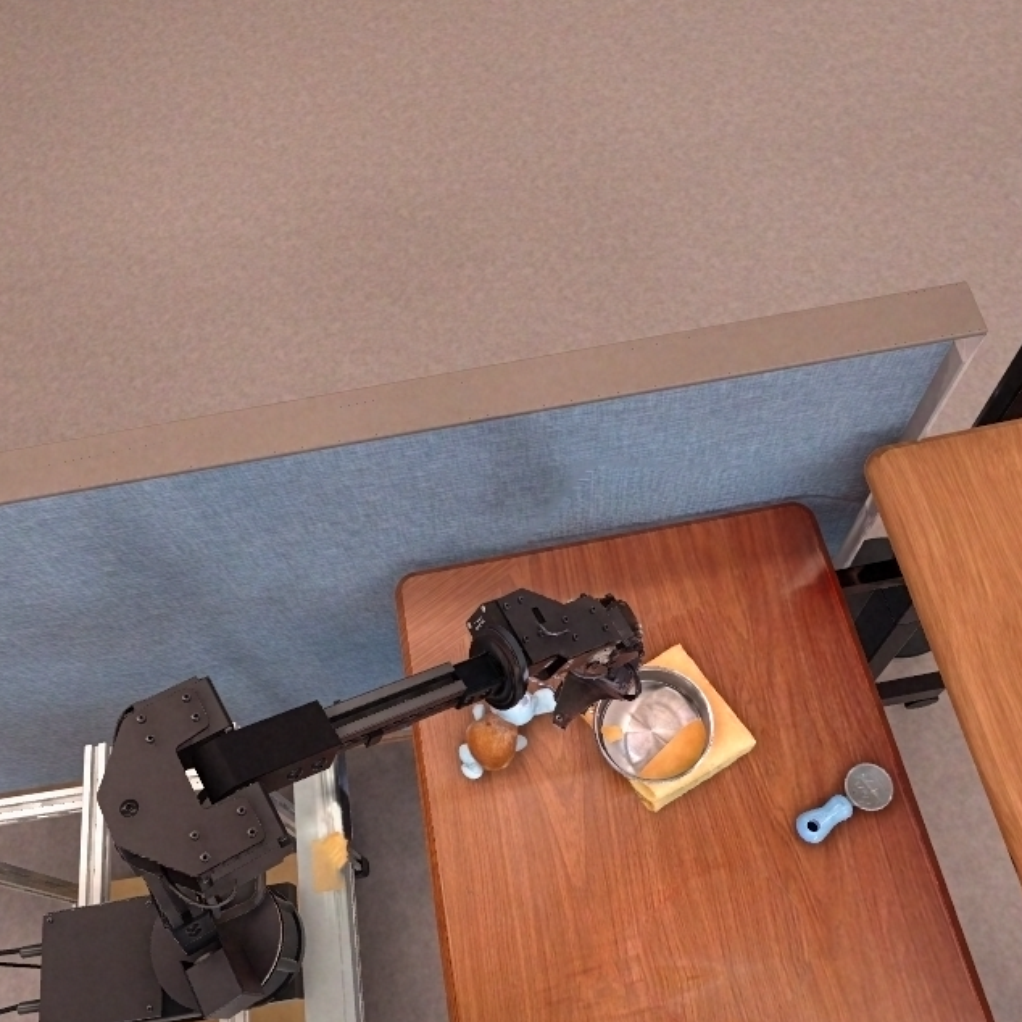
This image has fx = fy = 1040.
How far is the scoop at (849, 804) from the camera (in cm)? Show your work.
Physical span ≈ 8.5 cm
Opposite edges: (809, 841), (885, 772)
Span in pixels = √((885 − 809)² + (841 − 772)²) = 103 px
Depth = focal length × physical span / span in pixels = 1040 × 8.5 / 103 = 85.8 cm
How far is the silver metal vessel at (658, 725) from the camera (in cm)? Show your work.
Physical span ≈ 9.8 cm
Opposite edges: (609, 765), (701, 691)
Span in pixels = √((701 − 609)² + (765 − 691)²) = 118 px
Depth = focal length × physical span / span in pixels = 1040 × 9.8 / 118 = 86.4 cm
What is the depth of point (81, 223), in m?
2.096
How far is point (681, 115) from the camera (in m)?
2.016
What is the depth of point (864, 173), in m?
1.899
